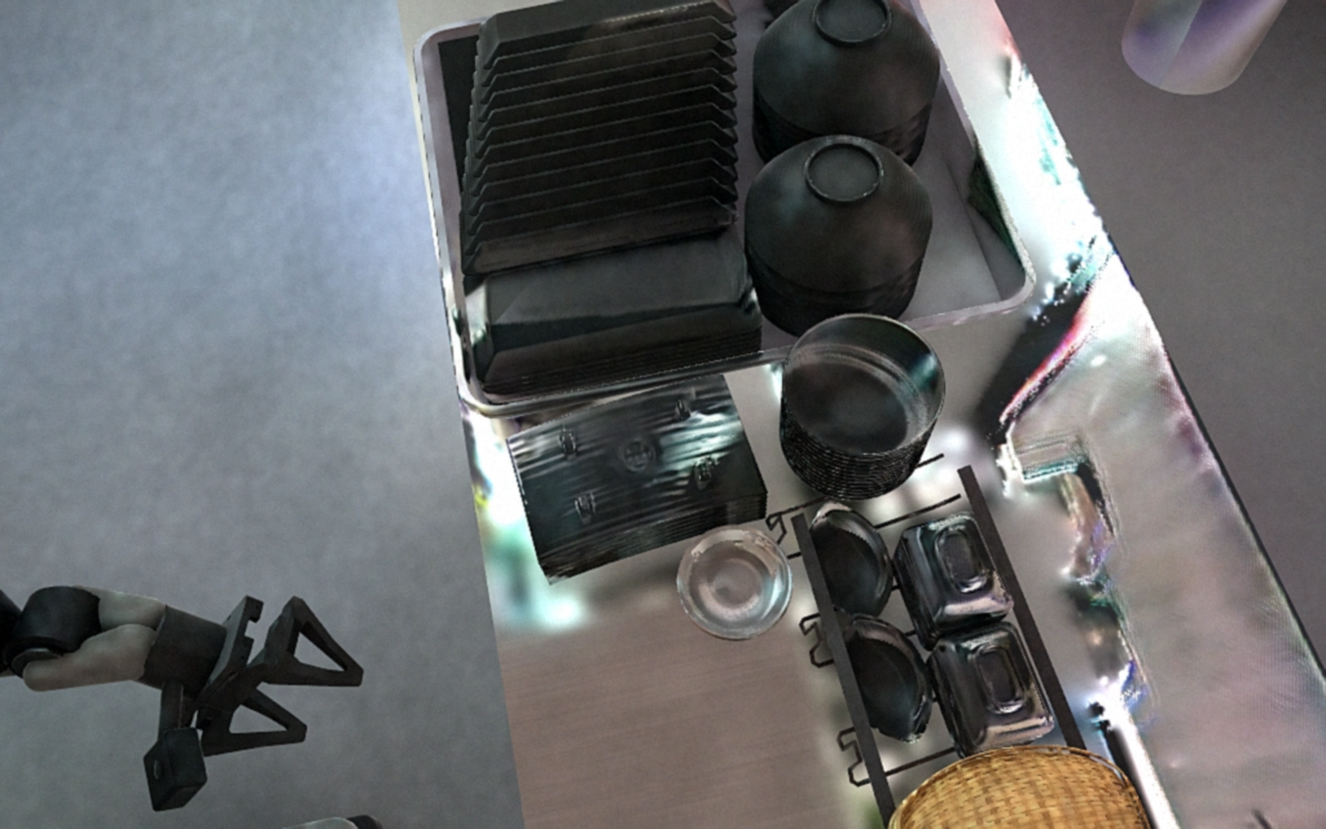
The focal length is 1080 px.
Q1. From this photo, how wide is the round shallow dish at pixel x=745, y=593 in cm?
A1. 10.2 centimetres

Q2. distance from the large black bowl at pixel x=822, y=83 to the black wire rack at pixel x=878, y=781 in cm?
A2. 65.3 centimetres

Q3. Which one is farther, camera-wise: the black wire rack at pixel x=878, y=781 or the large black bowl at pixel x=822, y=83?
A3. the large black bowl

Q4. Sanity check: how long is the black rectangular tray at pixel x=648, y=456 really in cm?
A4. 21.0 centimetres

